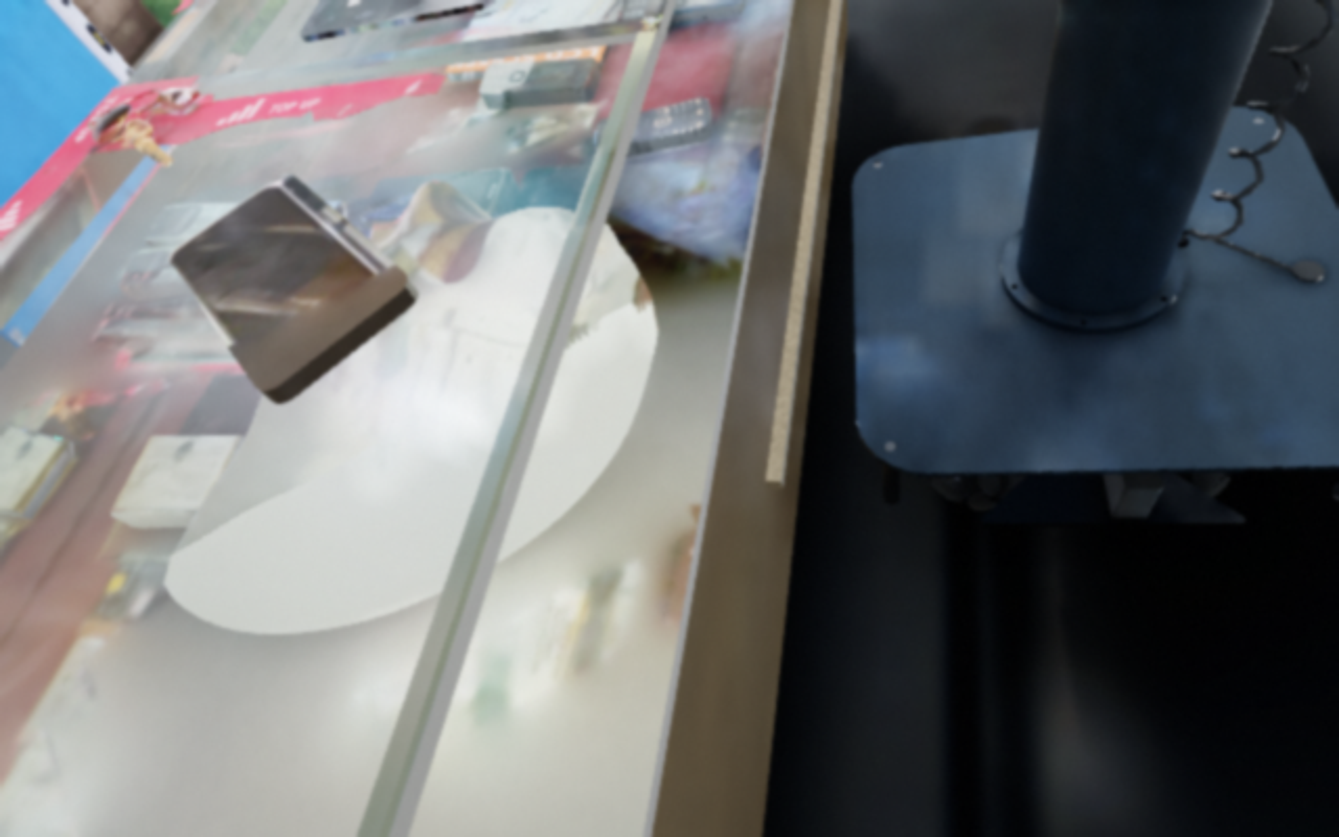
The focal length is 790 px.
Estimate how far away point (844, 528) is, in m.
1.092
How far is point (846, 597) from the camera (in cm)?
103.8
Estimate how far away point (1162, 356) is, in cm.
83.4
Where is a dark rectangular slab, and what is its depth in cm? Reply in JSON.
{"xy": [296, 247], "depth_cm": 43.0}
